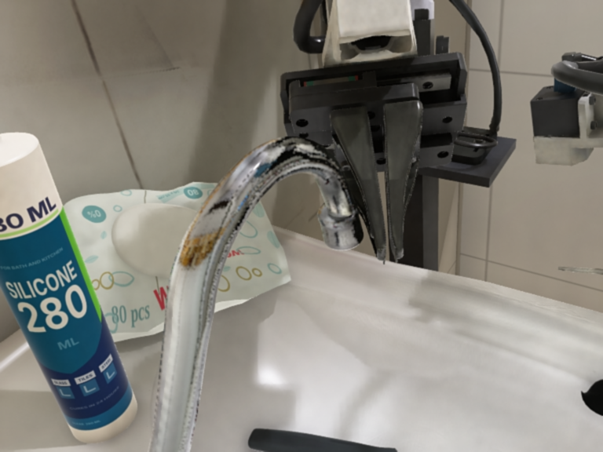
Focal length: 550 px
**Need depth of the chrome tap spout @ <186, 292> from the camera.**
19.0 cm.

**Need depth of the surface at <66, 230> from the camera.**
31.8 cm.

**Need depth of the surface at <311, 127> from the camera.**
30.2 cm.

**Need depth of the surface at <444, 58> from the camera.**
29.1 cm.

